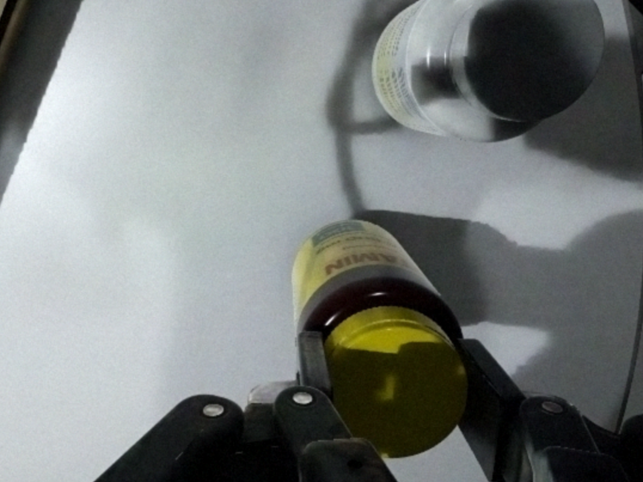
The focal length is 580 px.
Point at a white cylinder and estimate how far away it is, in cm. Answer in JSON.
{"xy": [534, 55], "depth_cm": 16.5}
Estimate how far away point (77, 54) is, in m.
0.263
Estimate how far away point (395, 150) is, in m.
0.275
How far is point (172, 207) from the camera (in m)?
0.281
